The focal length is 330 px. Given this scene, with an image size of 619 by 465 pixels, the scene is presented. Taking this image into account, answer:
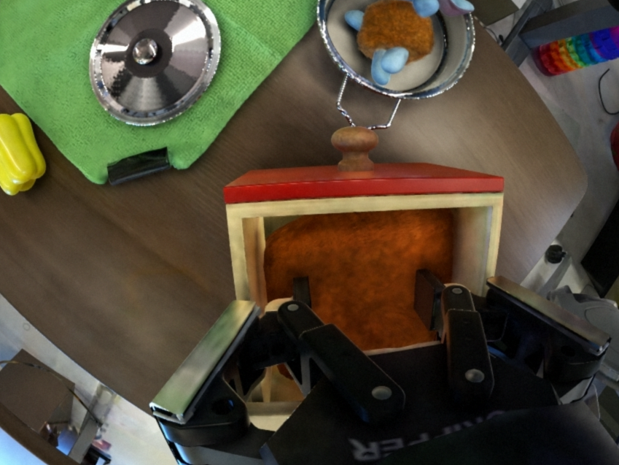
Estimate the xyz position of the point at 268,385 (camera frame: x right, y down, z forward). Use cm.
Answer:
(-2.2, 8.6, 17.1)

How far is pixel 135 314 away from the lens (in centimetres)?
23.4

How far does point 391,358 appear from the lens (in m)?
0.094

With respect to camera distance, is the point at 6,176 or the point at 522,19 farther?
the point at 522,19

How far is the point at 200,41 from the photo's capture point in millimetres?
177

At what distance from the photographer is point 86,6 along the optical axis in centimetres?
16.2

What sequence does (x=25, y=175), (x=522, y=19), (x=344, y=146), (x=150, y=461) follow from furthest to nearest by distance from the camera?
1. (x=150, y=461)
2. (x=522, y=19)
3. (x=25, y=175)
4. (x=344, y=146)

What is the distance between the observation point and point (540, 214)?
23.1 cm

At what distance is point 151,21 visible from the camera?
0.551 feet

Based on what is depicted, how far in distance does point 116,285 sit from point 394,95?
0.240 metres

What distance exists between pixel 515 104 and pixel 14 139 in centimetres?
36.9

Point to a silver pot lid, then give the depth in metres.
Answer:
(155, 82), 0.181 metres

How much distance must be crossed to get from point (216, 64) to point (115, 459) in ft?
6.459

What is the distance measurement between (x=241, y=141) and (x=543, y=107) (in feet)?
0.777

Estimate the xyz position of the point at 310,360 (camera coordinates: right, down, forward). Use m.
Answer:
(0.000, 0.040, 0.097)

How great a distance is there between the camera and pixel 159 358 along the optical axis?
0.811ft

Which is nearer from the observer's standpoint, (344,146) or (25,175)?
(344,146)

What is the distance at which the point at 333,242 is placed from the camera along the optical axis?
5.97 inches
